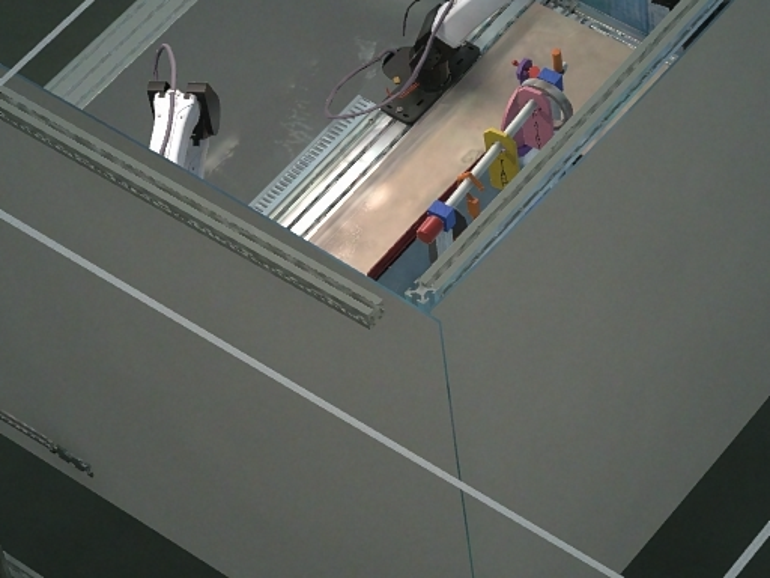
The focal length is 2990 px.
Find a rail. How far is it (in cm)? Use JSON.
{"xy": [427, 226], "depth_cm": 434.6}
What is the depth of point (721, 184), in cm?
404.1
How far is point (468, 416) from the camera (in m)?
3.748
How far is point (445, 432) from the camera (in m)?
3.705
